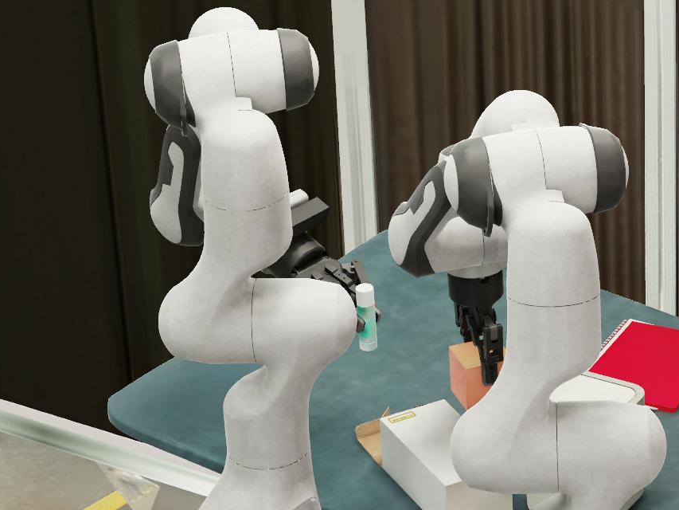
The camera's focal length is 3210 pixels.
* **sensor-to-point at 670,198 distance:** 4.9 meters
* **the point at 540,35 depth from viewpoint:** 4.9 meters
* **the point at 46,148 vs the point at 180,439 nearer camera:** The point at 180,439
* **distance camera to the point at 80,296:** 5.7 meters
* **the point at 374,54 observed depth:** 5.1 meters
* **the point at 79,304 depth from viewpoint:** 5.7 meters
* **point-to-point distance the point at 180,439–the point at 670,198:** 0.9 meters
